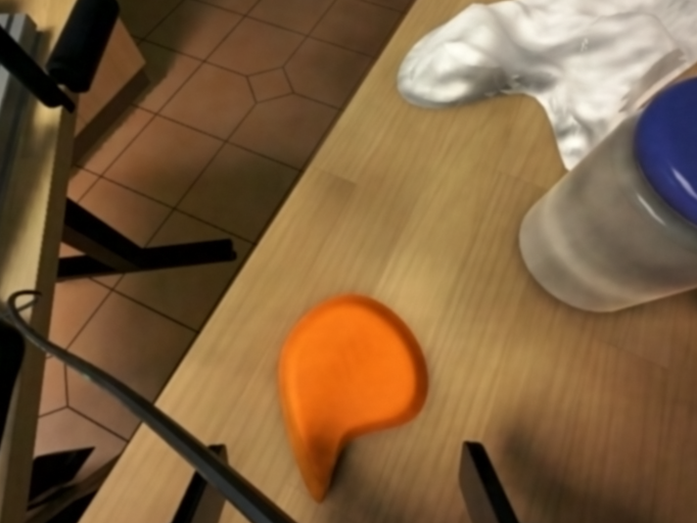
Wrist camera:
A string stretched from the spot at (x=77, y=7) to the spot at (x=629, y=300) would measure twenty-nine inches.
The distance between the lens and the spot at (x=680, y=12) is eleven inches.
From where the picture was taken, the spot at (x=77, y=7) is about eighteen inches away.
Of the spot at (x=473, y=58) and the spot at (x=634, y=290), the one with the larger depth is the spot at (x=473, y=58).
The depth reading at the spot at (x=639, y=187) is five inches.
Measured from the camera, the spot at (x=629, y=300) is seven inches away.
